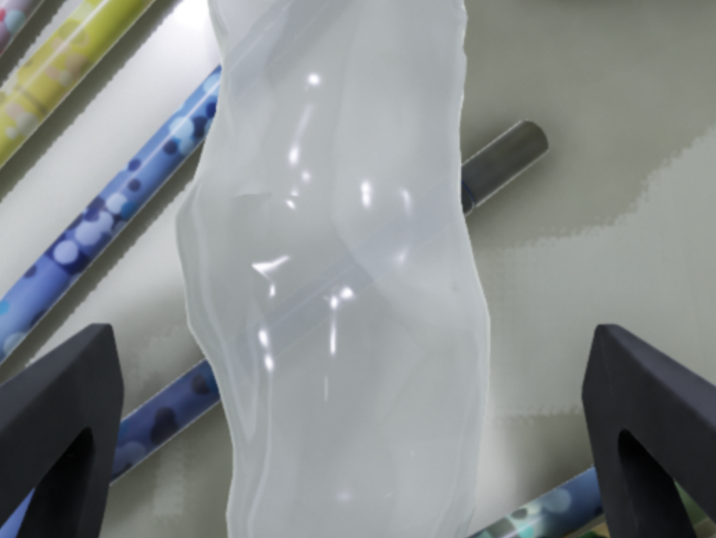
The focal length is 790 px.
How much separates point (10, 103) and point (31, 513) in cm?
8.0

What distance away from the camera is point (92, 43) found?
0.495 feet

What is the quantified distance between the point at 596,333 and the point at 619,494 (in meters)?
0.021

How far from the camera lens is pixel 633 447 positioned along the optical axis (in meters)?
0.106

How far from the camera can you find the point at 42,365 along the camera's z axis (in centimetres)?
9.4

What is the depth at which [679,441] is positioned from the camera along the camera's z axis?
0.088m

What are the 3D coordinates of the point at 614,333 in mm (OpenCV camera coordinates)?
(34, 8, 108)

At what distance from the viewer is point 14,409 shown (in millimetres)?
82

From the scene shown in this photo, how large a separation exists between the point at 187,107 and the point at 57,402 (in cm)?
7.7

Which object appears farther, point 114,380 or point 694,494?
point 114,380

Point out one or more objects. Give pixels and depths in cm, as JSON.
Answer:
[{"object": "clear bottle", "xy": [301, 262], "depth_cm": 11.3}]

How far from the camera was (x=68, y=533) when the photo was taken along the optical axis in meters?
0.098

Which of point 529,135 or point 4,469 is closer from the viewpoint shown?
point 4,469

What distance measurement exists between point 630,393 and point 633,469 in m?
0.011

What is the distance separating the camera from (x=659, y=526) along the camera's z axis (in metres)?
0.101

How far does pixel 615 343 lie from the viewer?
105mm

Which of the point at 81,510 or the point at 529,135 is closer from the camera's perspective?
the point at 81,510

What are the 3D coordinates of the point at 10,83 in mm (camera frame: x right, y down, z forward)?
(-66, -35, 146)
